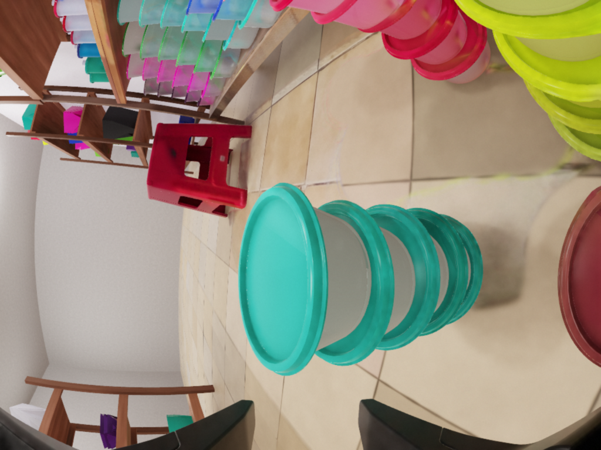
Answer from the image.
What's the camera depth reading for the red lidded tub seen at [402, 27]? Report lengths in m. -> 0.253 m
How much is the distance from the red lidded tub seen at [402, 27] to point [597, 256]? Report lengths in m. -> 0.310 m
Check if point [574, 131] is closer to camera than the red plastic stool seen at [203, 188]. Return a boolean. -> true
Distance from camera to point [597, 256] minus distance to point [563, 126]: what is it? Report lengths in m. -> -0.060 m
